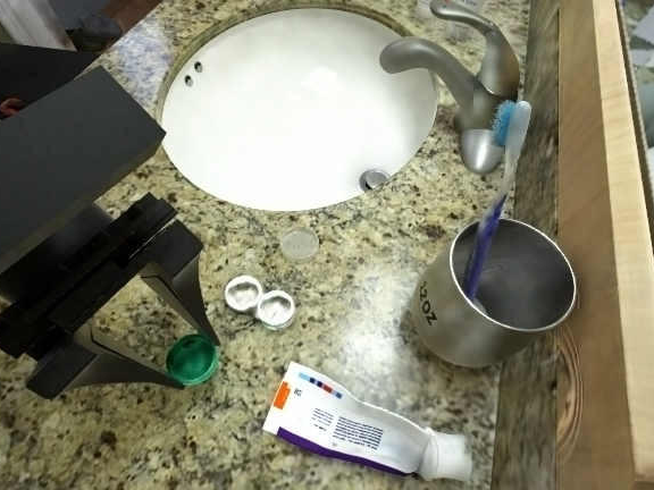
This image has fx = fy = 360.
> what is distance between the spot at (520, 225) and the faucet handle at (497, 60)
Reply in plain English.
Close to 21.6 centimeters.
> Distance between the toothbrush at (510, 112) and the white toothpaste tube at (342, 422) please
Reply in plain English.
Just about 23.1 centimeters.
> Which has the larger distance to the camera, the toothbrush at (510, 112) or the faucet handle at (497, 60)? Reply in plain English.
The faucet handle is further.
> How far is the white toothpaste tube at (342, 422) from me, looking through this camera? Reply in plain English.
About 26.1 centimeters from the camera.
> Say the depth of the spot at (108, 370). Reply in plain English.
Its depth is about 17.4 centimeters.
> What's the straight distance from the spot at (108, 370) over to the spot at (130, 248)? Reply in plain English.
Straight line: 6.4 centimeters.
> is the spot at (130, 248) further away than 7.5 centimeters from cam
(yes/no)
Yes
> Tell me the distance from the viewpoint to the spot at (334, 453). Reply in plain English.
Estimated at 25.7 centimeters.
